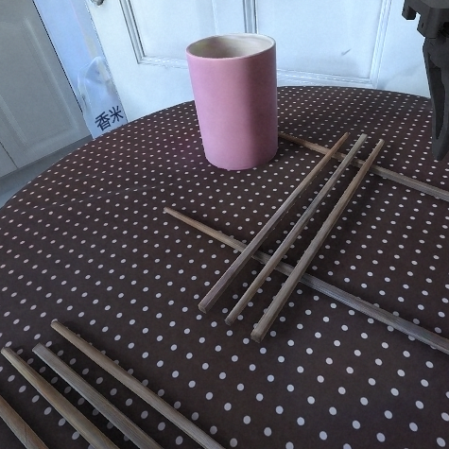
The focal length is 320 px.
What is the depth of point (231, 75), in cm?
27.2
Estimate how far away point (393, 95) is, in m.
0.445
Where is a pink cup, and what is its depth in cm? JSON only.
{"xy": [229, 102], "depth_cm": 28.8}
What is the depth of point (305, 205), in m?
0.289
